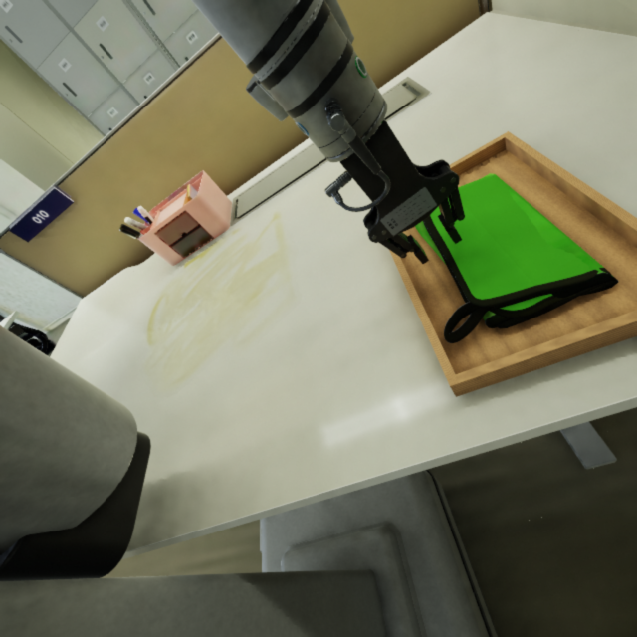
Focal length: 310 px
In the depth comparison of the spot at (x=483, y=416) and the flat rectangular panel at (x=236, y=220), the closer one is the spot at (x=483, y=416).
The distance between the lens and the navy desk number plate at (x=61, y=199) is 84 cm.
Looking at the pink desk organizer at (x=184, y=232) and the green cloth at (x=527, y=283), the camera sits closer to the green cloth.
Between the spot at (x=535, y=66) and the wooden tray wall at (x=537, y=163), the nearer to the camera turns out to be the wooden tray wall at (x=537, y=163).
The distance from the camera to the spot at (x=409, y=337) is 34 cm.
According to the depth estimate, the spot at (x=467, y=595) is 62 cm from the camera.
